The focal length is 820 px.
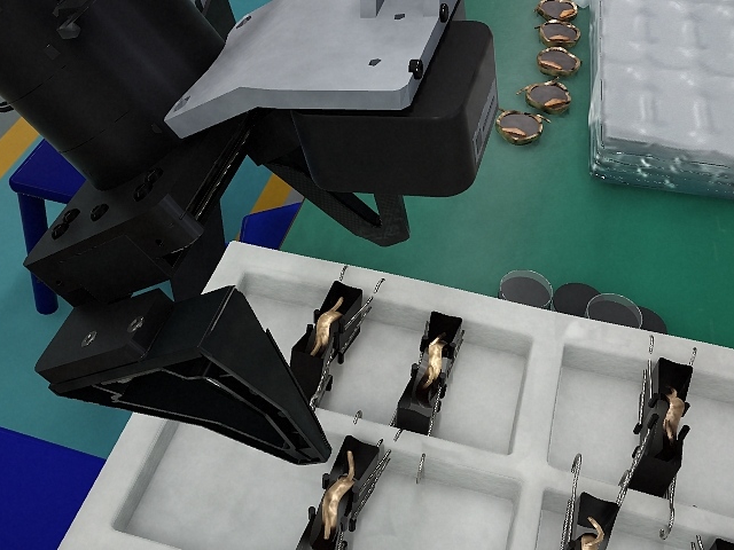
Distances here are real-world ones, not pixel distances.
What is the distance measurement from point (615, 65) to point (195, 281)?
17.38 inches

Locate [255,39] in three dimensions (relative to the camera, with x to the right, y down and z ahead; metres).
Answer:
(-0.029, -0.061, 0.210)

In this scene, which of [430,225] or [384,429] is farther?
[430,225]

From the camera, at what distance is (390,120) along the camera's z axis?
180 mm

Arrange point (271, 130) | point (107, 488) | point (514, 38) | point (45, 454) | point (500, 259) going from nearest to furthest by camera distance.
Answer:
1. point (271, 130)
2. point (107, 488)
3. point (500, 259)
4. point (514, 38)
5. point (45, 454)

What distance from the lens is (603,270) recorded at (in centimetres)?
63.2

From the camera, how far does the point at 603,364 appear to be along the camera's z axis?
1.746 ft

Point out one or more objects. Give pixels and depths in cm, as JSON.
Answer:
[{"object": "round rimmed disc", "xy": [546, 60], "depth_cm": 80.9}]

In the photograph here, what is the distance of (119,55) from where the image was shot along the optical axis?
206 millimetres

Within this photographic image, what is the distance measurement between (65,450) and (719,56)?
2.685 ft

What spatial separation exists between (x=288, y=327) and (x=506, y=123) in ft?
1.012

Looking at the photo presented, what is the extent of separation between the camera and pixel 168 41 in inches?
8.37

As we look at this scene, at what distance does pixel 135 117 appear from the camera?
0.213 metres

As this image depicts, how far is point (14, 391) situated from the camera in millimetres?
1394

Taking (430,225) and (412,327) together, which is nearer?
(412,327)

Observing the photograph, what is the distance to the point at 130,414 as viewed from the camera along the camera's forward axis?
4.504ft

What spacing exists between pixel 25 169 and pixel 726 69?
3.324 ft

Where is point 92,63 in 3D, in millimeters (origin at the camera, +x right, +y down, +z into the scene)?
(-69, -53, 204)
